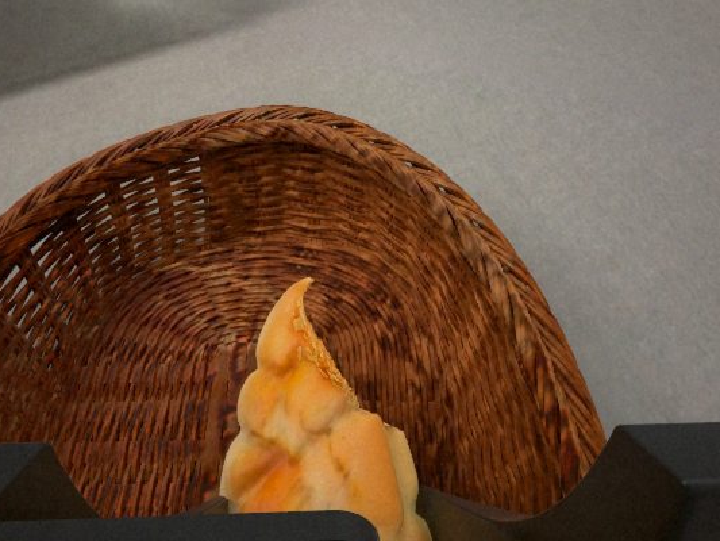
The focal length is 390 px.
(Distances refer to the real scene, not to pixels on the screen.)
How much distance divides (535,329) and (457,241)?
40 millimetres

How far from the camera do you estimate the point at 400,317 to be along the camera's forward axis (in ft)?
0.602

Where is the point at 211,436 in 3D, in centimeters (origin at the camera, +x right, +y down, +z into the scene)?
(-6.3, 7.0, 16.1)

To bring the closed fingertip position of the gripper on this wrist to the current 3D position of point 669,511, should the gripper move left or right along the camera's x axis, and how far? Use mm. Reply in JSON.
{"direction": "right", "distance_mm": 50}

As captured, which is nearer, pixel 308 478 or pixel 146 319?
pixel 308 478

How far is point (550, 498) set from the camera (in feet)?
0.416

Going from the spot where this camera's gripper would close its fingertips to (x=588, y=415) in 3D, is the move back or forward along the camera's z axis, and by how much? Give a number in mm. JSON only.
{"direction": "back", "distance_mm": 26}

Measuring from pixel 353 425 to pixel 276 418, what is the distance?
2.6cm

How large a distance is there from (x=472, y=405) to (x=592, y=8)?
294mm

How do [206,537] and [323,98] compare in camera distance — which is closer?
[206,537]

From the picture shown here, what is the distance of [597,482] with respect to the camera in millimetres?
58

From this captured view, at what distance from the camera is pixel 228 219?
0.638ft

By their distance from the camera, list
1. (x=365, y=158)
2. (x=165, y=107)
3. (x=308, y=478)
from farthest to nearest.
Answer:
(x=165, y=107), (x=365, y=158), (x=308, y=478)

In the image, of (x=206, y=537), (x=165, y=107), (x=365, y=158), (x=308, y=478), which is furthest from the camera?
(x=165, y=107)

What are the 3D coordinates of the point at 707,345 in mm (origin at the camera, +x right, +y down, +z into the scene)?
(156, 34, 188)

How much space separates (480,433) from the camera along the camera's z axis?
0.152m

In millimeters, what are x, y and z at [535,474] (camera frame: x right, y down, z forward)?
(57, 67, 132)

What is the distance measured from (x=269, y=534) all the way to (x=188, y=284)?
6.78 inches

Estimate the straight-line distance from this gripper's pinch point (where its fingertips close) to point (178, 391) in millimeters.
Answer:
78

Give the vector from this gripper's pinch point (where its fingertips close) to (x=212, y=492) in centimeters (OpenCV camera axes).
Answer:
(-4.5, 0.5, 0.8)

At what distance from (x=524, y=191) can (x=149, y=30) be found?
286mm

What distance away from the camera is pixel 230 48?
0.269 metres

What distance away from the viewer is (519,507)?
0.440ft

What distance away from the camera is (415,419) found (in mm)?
166

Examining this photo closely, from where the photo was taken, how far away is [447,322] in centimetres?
16.9

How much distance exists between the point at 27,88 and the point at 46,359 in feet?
0.689

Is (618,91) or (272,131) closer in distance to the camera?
(272,131)
